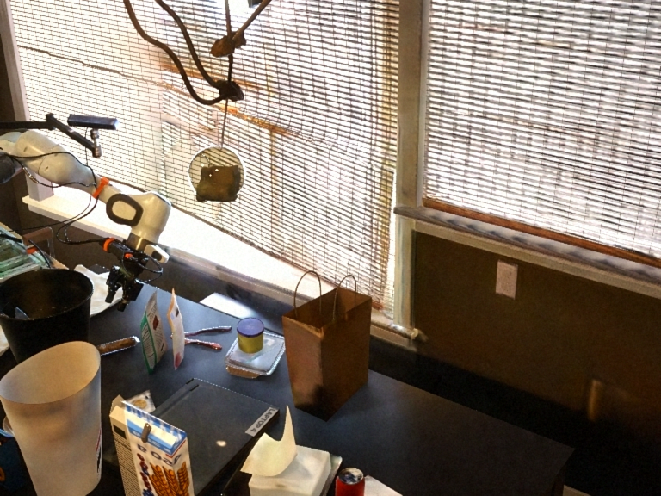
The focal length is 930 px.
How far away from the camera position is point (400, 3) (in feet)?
9.05

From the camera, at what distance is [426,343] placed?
3246 mm

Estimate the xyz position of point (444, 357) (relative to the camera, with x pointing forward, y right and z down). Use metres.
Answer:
(3.224, 0.396, 0.381)

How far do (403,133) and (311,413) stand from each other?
97.1 cm

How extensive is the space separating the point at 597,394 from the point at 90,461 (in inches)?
62.36

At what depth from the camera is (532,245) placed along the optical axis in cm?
278.5

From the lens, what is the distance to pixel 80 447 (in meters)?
2.12

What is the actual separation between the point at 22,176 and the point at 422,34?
229.5cm

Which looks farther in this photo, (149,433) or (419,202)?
(419,202)

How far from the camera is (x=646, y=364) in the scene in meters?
2.77

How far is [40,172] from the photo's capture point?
2682mm

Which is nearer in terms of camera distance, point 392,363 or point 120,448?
point 120,448

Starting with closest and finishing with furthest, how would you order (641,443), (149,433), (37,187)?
(149,433)
(641,443)
(37,187)

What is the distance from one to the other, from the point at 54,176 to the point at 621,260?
1.65m

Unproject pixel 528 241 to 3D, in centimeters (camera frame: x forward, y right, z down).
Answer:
(280.2, 59.6, -1.9)

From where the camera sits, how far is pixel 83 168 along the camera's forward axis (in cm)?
273.2

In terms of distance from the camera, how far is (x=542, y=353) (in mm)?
2977
